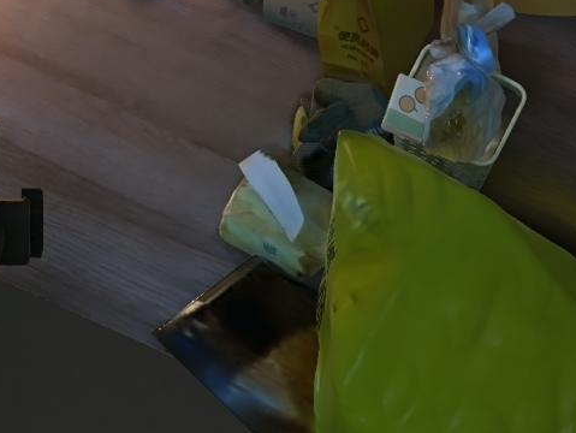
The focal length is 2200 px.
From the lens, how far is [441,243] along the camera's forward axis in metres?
2.034

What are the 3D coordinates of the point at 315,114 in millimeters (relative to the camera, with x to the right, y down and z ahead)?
(29, -107, 2320)

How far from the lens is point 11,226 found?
6.759 ft

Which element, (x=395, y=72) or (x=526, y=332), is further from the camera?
(x=395, y=72)

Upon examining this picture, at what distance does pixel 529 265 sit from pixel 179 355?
37.6 centimetres

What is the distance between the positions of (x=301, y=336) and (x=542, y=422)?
0.290m

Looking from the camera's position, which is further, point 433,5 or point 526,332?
point 433,5

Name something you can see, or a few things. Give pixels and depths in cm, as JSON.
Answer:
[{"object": "pale green tissue pack", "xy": [290, 226], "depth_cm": 221.9}, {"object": "yellow-green plastic bag", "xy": [467, 326], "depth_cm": 202.8}]

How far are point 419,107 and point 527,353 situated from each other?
1.048 ft

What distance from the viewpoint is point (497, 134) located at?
2.247 m

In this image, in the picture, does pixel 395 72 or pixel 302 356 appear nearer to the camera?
pixel 302 356

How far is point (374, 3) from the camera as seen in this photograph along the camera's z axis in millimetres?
2277

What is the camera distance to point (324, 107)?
7.686 ft

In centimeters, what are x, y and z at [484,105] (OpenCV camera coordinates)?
(19.6, -11.1, 220.7)

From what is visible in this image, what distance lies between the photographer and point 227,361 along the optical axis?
219.9 centimetres

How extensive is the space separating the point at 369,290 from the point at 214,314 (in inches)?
9.69

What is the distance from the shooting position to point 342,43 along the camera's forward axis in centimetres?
235.0

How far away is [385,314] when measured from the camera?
2021 mm
